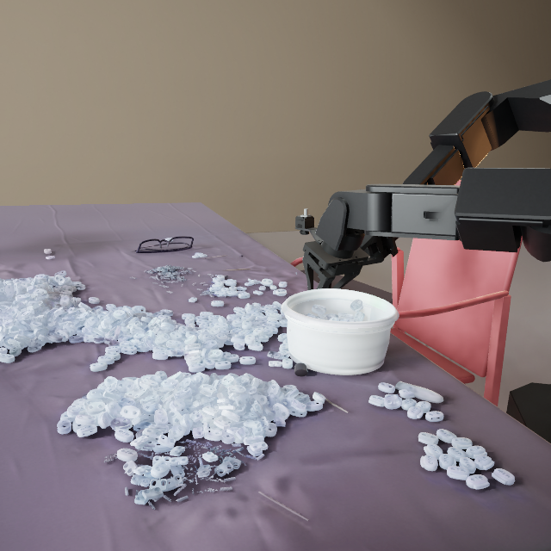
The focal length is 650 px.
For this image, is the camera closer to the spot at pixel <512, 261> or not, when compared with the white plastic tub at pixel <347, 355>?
no
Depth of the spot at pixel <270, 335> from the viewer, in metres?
The spot at pixel <270, 335> sits 1.02 m from the camera.
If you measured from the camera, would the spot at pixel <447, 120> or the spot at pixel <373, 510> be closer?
Of the spot at pixel <373, 510> and the spot at pixel <447, 120>, the one nearer the lens is the spot at pixel <373, 510>.
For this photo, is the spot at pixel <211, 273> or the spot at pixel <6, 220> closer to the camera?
Of the spot at pixel <211, 273> and the spot at pixel <6, 220>, the one in front from the camera's view is the spot at pixel <211, 273>.
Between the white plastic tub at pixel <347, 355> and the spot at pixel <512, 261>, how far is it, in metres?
As the crow flies, the spot at pixel <512, 261> to the white plastic tub at pixel <347, 355> is 0.64 m.
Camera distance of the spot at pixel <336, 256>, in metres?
The depth of the spot at pixel <336, 256> is 1.08 m.
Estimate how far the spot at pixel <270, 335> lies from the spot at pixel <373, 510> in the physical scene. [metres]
The 3D distance between the spot at pixel <373, 510> and the spot at pixel <270, 335> comes to 0.44 m.
